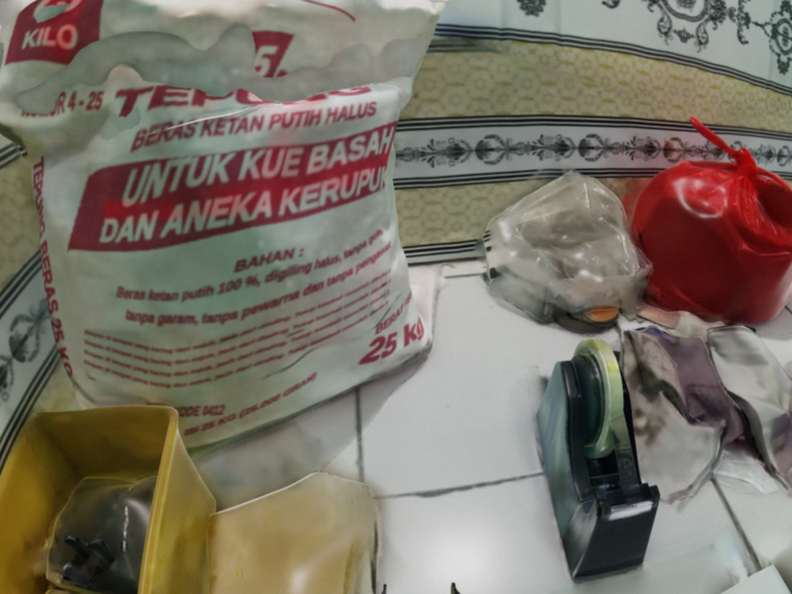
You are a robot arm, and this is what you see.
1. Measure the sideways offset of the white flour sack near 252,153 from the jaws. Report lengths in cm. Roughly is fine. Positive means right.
-9
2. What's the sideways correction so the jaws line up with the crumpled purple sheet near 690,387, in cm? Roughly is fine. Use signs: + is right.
+29
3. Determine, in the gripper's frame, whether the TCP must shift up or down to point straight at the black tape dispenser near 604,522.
down
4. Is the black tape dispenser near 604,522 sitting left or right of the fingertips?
right
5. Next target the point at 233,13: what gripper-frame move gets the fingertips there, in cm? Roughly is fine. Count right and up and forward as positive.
-10, +24, +11
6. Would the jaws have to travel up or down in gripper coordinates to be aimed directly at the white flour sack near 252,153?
up
